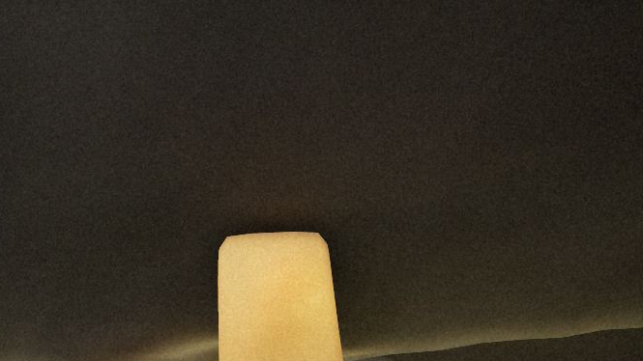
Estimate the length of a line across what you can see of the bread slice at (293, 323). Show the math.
True span ≈ 1.7 cm
Endpoints: (218, 325), (338, 323)
Span in the image = sqrt((338 - 218)^2 + (325 - 323)^2) = 120 px
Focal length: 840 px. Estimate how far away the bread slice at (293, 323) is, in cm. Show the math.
Depth = focal length * true span / span in the image = 840 * 1.7 / 120 = 11.9 cm
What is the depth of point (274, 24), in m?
0.103
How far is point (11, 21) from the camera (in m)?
0.118
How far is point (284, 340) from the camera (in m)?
0.115
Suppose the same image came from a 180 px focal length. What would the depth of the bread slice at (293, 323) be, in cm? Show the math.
Depth = focal length * true span / span in the image = 180 * 1.7 / 120 = 2.5 cm
